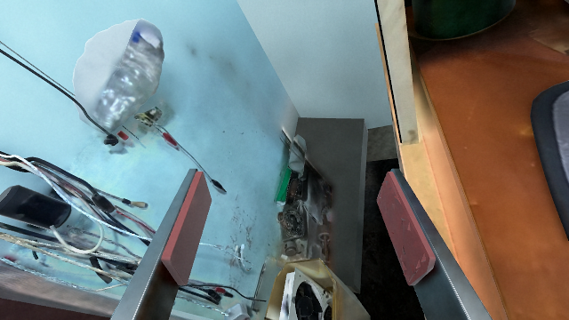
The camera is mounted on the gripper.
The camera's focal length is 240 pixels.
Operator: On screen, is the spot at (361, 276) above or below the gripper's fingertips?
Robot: Below
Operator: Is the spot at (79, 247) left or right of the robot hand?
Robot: Left
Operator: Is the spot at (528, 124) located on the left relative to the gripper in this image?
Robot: No
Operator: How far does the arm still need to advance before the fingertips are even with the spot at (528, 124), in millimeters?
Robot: 86 millimeters
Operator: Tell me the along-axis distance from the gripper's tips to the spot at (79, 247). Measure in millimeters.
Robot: 102 millimeters
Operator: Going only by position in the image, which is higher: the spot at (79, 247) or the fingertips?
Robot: The fingertips
